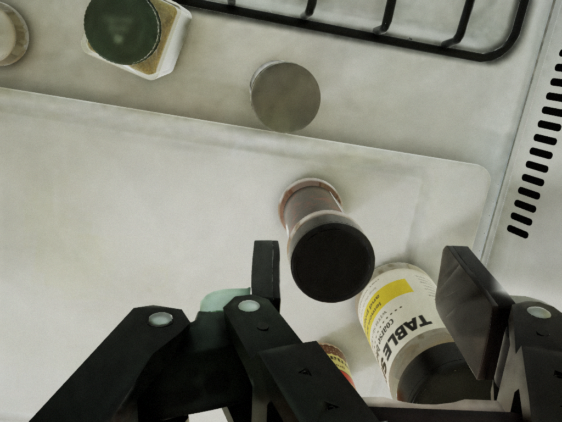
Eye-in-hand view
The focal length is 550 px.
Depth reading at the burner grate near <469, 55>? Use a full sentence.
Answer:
The camera sees the burner grate near <469, 55> at a depth of 0.443 metres.
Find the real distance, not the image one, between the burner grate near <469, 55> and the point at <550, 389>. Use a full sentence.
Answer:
A straight line from the burner grate near <469, 55> to the point at <550, 389> would be 0.397 metres long.
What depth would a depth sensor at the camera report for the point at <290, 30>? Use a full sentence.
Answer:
From the viewpoint of this photo, the point at <290, 30> is 0.430 metres away.
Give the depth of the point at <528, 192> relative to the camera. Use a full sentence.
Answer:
Along the camera's viewing axis, the point at <528, 192> is 0.442 metres out.
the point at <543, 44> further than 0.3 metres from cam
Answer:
Yep
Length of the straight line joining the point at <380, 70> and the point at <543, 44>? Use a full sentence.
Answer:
From the point at <380, 70> to the point at <543, 44> it is 0.132 metres.
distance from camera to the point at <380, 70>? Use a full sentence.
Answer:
The point at <380, 70> lies at roughly 0.443 metres from the camera.
